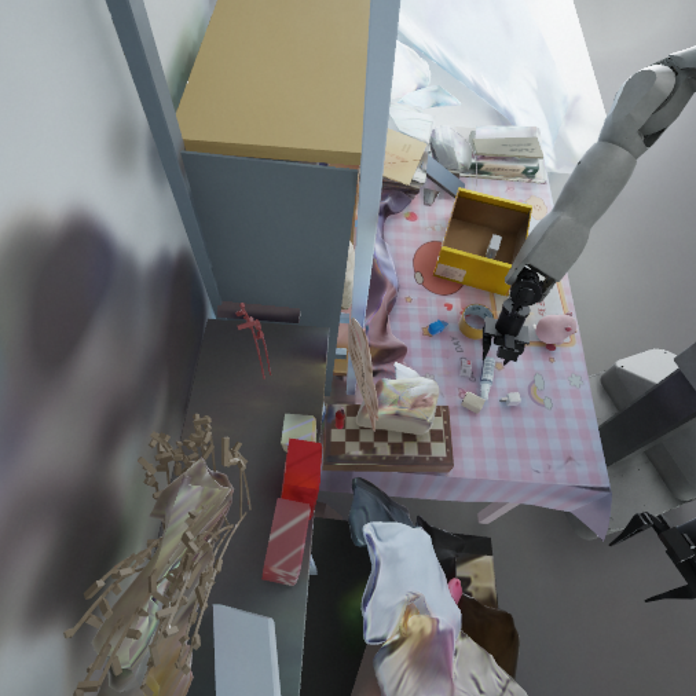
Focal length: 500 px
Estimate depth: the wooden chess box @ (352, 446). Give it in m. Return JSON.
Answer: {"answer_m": 1.13}
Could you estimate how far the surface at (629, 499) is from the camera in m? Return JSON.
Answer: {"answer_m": 1.63}
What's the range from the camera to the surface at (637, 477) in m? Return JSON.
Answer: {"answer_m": 1.67}
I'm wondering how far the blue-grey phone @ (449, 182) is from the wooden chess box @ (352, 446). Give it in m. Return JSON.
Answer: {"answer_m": 0.90}
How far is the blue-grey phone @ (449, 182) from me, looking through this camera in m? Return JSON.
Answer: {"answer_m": 1.56}
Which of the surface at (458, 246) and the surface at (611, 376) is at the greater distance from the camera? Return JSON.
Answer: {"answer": "surface at (611, 376)"}
